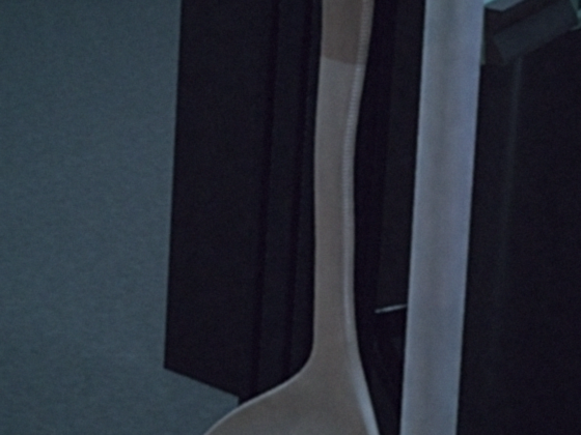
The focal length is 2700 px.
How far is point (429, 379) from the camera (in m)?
0.91
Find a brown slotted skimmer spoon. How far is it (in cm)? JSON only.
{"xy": [321, 413], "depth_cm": 89.9}
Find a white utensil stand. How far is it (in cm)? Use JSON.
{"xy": [459, 69], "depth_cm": 87.9}
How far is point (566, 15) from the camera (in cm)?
98.7
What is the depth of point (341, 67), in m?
0.85
